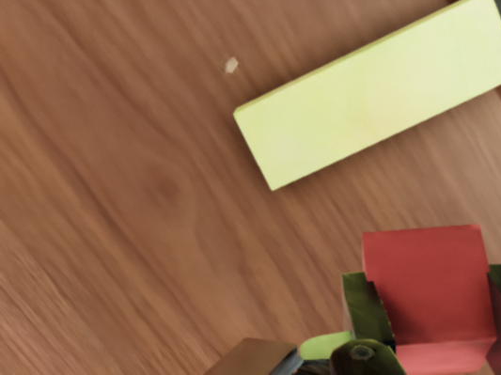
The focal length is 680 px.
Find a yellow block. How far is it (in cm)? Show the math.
Location: (450, 72)
Edges: (359, 48), (399, 132)
Size in the image = √((399 - 359)² + (132 - 48)²) = 93 px
Real size ≈ 3.0 cm
Distance = focal length × real size / size in the image = 680 × 3.0 / 93 = 21.9 cm
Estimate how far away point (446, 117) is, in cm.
23.5
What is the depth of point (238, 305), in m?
0.25
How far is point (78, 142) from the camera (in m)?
0.24
